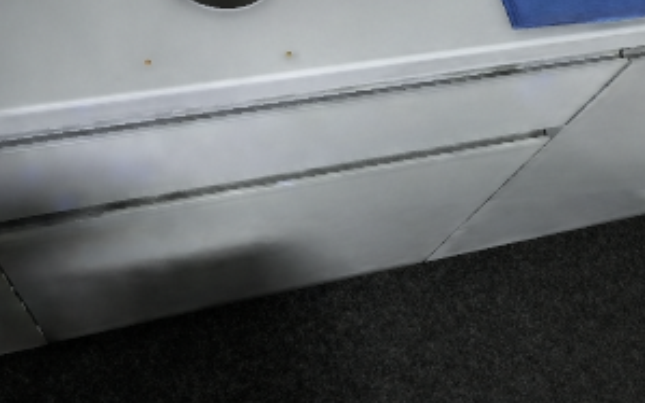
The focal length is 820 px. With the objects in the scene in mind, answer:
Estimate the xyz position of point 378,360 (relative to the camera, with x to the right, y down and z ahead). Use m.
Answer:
(0.100, 0.281, 1.465)

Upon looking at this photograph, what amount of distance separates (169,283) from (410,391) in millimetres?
550

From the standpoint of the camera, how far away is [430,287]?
1.528 metres

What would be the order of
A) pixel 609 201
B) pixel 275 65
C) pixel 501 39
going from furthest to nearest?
pixel 609 201 → pixel 501 39 → pixel 275 65

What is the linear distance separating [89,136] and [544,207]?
0.801 m

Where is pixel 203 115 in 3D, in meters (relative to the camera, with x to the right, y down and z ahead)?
(-0.095, -0.070, 0.671)

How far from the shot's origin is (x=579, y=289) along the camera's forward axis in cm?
157.9

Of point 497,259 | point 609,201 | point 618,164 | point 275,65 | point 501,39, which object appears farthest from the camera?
point 497,259

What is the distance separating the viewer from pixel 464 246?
53.88 inches

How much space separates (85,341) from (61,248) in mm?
575

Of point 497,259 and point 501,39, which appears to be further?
point 497,259

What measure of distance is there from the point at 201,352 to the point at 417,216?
1.684 ft

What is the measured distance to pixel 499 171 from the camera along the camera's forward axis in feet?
3.265

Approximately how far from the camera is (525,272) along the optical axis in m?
1.572

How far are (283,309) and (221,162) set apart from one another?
756mm

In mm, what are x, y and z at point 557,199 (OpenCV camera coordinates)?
(353, -3, 1214)

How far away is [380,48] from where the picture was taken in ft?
2.065

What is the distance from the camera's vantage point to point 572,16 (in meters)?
0.667

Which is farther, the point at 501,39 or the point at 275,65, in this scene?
the point at 501,39

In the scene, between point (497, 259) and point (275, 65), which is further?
point (497, 259)

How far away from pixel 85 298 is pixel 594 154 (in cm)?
67.1

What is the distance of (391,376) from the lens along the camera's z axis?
1.460 m

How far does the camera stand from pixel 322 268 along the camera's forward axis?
1.250 metres
